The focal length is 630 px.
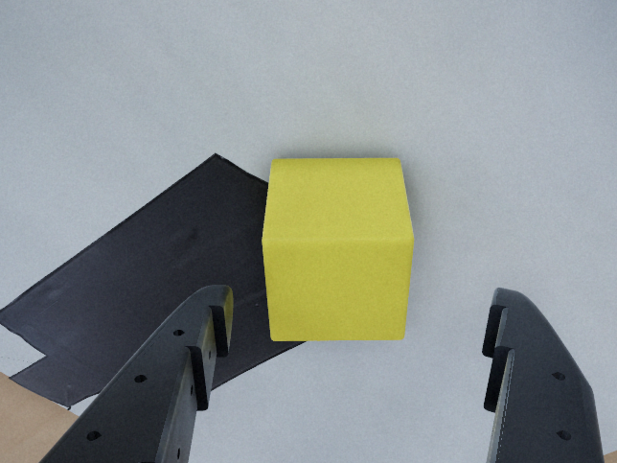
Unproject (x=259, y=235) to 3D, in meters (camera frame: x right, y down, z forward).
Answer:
(-0.010, 0.001, 0.134)

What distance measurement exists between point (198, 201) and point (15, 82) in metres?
0.04

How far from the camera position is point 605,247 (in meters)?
0.13

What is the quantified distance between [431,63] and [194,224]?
0.189 feet

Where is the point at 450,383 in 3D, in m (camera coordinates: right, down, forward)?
(0.037, 0.039, 0.164)

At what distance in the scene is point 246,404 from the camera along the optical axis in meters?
0.17

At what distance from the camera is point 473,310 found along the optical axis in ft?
0.48

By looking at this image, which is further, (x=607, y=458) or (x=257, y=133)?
(x=607, y=458)

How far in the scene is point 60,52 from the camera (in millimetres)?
109

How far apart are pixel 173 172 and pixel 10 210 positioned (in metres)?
0.04

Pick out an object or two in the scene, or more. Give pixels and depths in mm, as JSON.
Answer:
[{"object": "yellow cube", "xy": [358, 284], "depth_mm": 108}]

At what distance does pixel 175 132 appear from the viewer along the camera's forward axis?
119 millimetres

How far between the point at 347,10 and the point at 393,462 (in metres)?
0.14

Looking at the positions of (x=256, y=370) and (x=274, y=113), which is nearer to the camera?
(x=274, y=113)

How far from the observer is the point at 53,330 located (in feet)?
0.50

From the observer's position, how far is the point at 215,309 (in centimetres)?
10.2

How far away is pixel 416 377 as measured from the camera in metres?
0.16

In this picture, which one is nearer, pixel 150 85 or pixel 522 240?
pixel 150 85
